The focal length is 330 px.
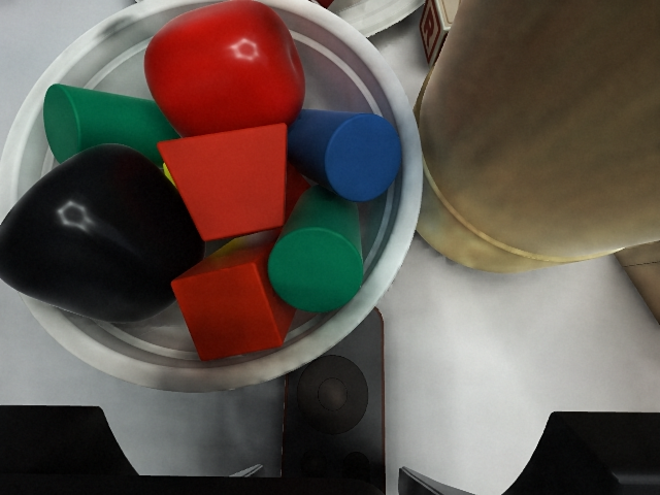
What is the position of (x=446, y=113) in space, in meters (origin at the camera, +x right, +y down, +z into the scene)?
(0.034, -0.040, 0.099)

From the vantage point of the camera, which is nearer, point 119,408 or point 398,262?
point 398,262

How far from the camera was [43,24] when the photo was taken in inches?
7.83

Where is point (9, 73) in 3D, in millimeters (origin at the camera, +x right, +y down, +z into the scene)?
(-185, -101, 193)

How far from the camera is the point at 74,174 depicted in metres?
0.089

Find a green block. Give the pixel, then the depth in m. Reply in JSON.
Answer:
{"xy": [317, 265], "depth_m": 0.097}

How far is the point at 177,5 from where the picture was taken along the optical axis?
132mm

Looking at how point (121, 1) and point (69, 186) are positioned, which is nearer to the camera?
point (69, 186)

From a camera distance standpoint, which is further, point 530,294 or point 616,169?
point 530,294

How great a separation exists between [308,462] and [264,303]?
90mm

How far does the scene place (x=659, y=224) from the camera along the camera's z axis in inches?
2.92

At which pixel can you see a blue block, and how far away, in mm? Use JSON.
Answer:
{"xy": [361, 159], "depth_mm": 108}

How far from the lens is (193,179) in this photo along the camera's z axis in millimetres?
102

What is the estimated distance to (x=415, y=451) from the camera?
0.153 meters

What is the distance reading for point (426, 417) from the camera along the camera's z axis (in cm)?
15.6

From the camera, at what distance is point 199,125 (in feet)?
0.400

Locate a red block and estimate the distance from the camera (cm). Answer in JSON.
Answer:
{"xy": [240, 180], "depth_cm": 10.3}

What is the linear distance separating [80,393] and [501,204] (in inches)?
7.87

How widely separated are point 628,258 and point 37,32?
34.5cm
